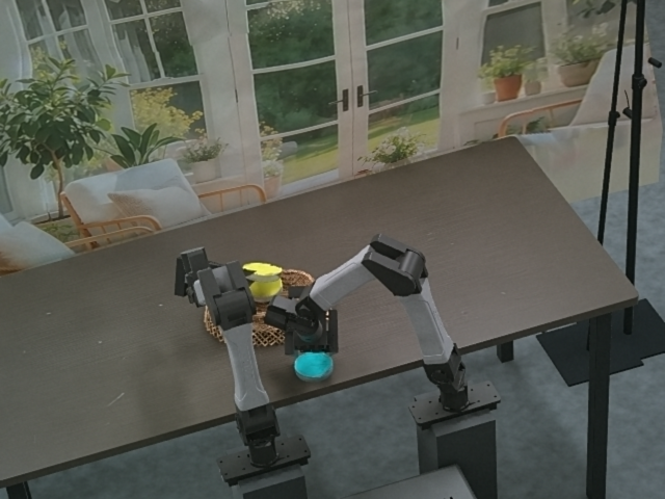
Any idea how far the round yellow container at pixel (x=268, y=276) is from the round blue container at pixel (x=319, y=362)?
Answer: My estimate is 0.24 m.
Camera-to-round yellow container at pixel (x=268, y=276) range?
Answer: Around 3.81 m.
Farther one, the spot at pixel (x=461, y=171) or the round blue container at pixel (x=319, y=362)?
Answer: My answer is the spot at pixel (x=461, y=171).
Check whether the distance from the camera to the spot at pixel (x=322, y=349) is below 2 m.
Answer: No.
